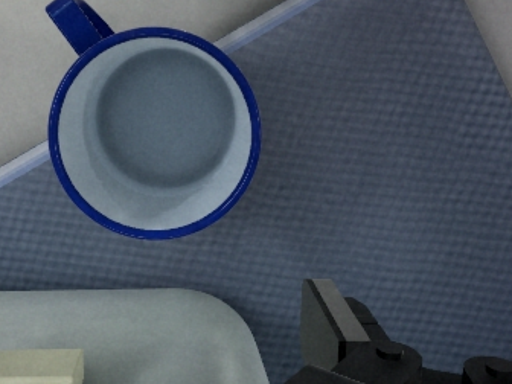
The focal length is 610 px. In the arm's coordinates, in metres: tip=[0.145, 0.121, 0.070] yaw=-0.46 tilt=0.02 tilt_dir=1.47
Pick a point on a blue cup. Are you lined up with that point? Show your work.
Blue cup: at (127, 145)
Spot straight below the gripper: (160, 194)
Error right in the picture ≈ -0.016 m
Error up in the picture ≈ 0.025 m
Picture right, in the arm's axes = (cos(yaw), sin(yaw)) = (cos(-0.46), sin(-0.46)) = (0.896, -0.444)
Picture up, in the arm's axes = (-sin(yaw), cos(yaw)) = (0.444, 0.896)
Move = error right * picture right + error up * picture up = -0.016 * (0.896, -0.444) + 0.025 * (0.444, 0.896) = (-0.003, 0.030) m
Goal = tip + move = (0.145, 0.121) + (-0.003, 0.030) = (0.142, 0.151) m
Distance to move = sqrt((-0.003)^2 + 0.030^2) = 0.030 m
Lined up (within 0.02 m)? 0.030 >= 0.02, so no
